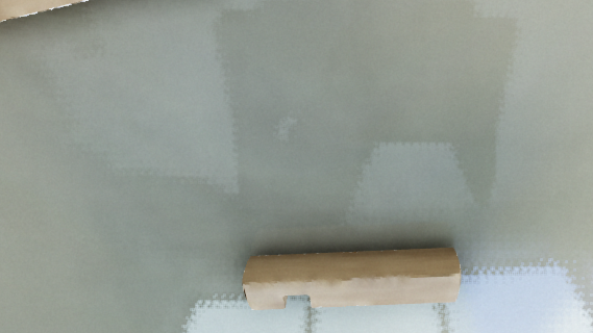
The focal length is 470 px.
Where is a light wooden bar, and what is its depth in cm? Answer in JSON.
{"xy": [443, 283], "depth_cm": 12.2}
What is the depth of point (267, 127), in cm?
11.0
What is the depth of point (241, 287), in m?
0.138
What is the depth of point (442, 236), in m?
0.129
